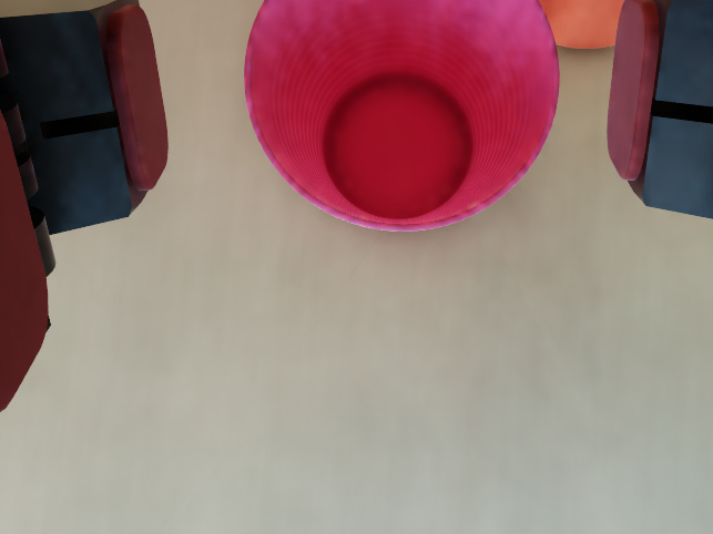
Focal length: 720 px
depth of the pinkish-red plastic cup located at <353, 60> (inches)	9
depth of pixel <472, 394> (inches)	10
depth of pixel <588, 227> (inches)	10
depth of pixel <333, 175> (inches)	10
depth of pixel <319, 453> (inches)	10
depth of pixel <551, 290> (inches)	10
